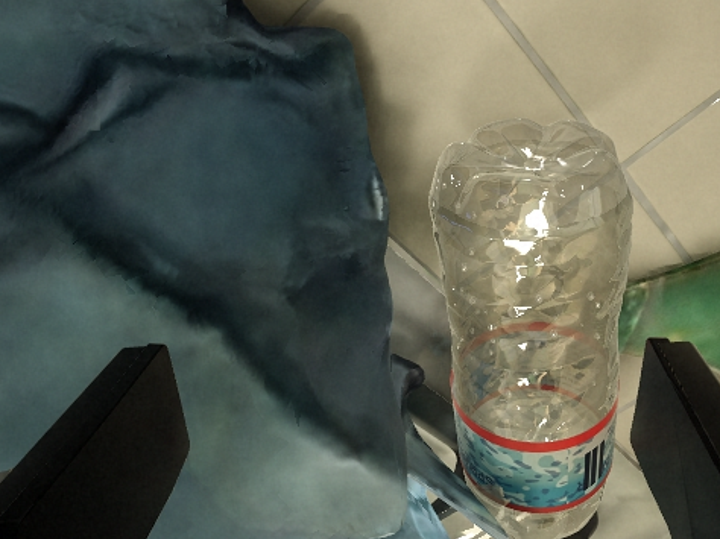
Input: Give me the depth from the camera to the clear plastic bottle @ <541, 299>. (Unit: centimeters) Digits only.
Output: 17.2
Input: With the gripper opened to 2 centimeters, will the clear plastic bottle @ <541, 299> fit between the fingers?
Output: No.
